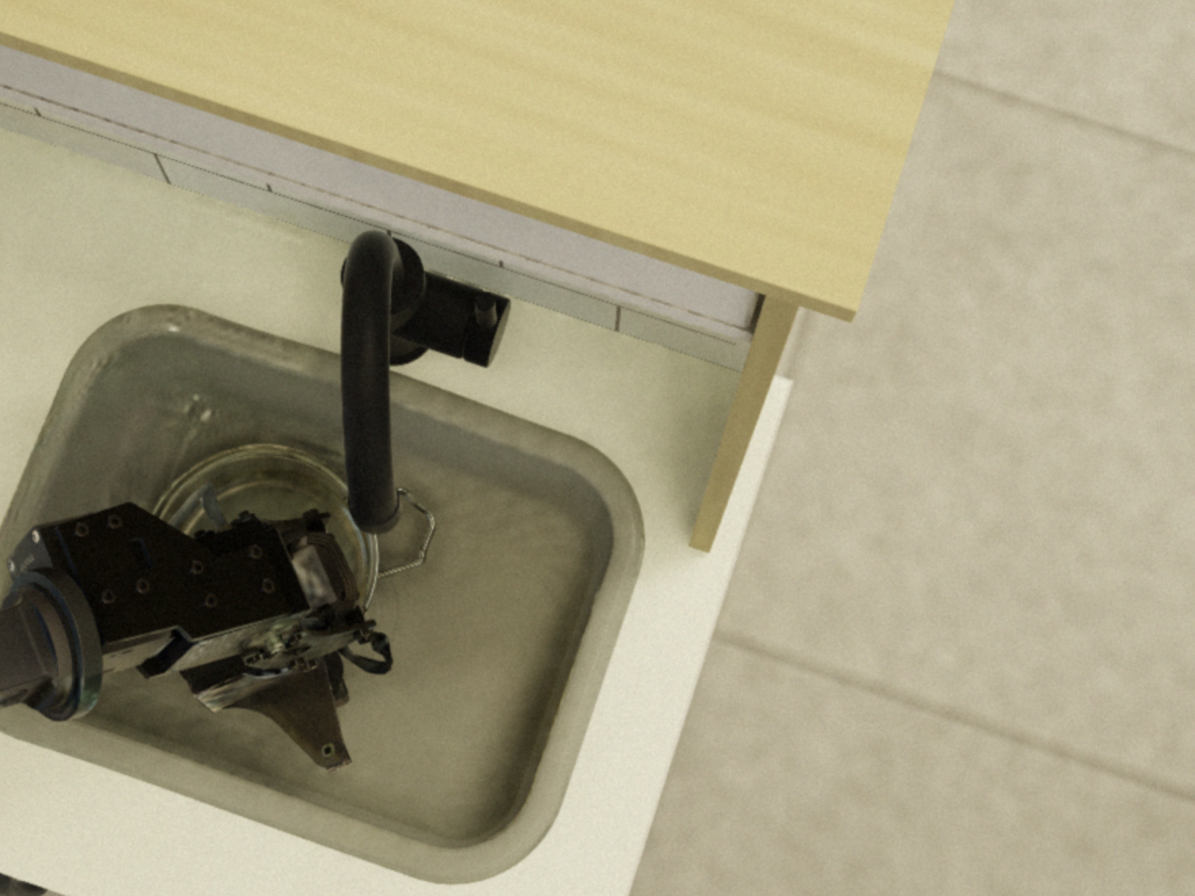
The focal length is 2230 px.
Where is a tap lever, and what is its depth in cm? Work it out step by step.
Location: (478, 352)
Edge pixels: (477, 364), (495, 293)
Apparent size = √((495 − 477)² + (364 − 293)²) = 73 px
Actual size ≈ 2.9 cm
Distance = focal length × actual size / apparent size = 2230 × 2.9 / 73 = 88.6 cm
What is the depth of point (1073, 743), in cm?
154.6
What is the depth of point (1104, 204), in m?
1.67
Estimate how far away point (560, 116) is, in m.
0.49
